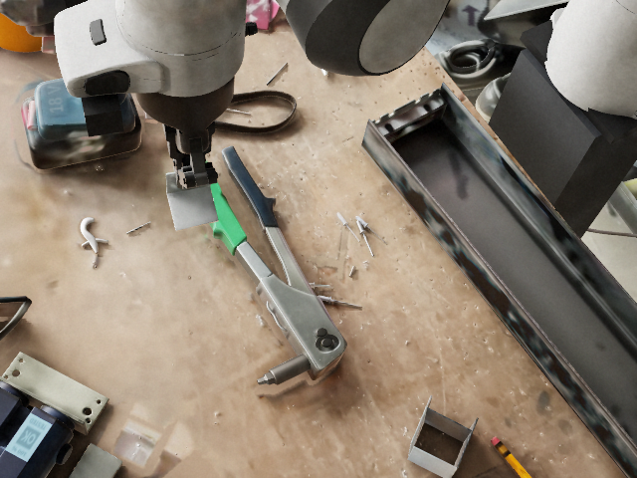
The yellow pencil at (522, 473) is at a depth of 0.875 meters.
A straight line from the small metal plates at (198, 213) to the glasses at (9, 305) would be 0.194 meters long.
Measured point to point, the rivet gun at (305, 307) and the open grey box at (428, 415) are 0.151 meters apart.
